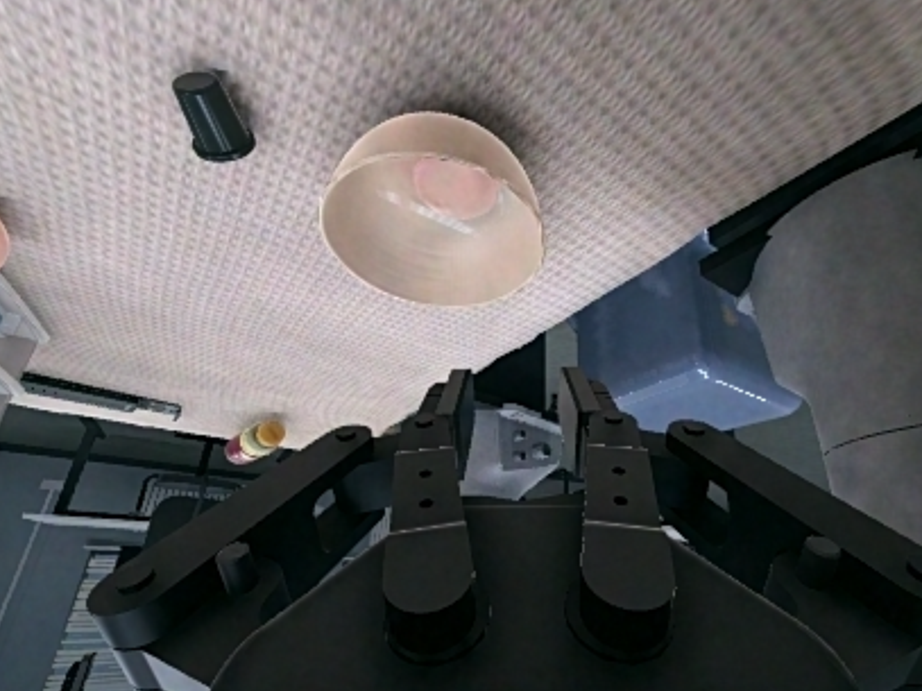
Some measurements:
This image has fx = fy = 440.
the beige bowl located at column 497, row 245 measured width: 115mm
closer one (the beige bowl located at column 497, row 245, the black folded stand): The beige bowl
